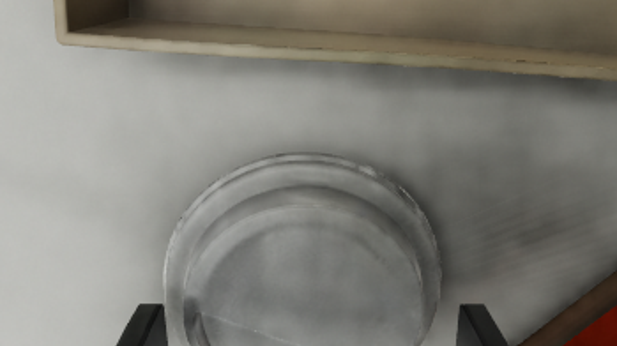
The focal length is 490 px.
**In which direction and by how much should the end effector translate sideways to align with the point at (89, 69)? Report lengths in centimeters. No need to be exact.**
left by 7 centimeters

**How far above or below the gripper's pointing line does the point at (89, 69) sit in the in-hand camera? Report lengths in centimeters. No need to be exact.**
up by 7 centimeters

